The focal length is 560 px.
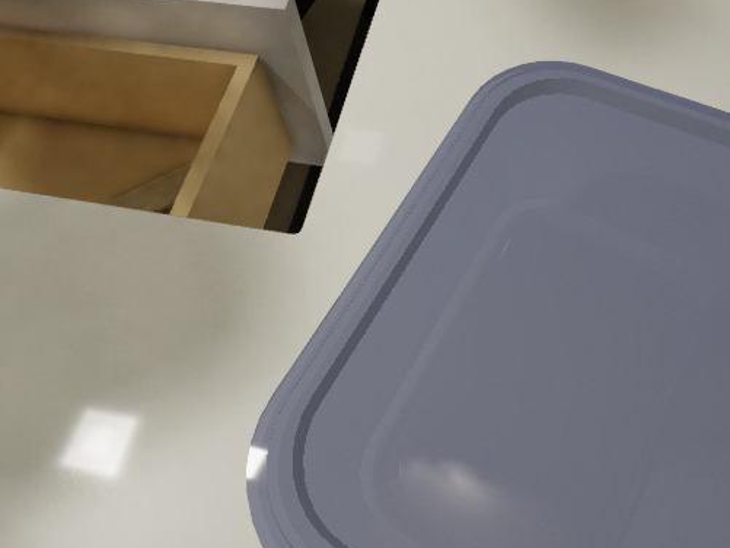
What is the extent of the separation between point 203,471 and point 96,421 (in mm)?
44

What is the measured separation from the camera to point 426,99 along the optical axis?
0.825 feet

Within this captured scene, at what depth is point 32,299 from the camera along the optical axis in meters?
0.24

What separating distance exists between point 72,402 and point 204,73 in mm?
290

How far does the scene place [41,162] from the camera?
526 mm

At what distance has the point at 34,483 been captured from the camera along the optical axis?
0.21m

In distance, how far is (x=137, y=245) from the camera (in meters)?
0.24

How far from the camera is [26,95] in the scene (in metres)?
0.52

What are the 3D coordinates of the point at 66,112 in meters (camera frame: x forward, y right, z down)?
(0.532, -0.269, -0.151)

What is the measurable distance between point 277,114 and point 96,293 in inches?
10.67

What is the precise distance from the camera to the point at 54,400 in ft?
0.71

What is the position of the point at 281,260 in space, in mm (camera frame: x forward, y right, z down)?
(228, -31, -7)

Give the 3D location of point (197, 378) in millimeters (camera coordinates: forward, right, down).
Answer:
(213, -59, 36)

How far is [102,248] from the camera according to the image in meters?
0.24

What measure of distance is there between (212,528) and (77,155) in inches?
17.09

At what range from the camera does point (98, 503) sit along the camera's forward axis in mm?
201

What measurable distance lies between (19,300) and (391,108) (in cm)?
17.0
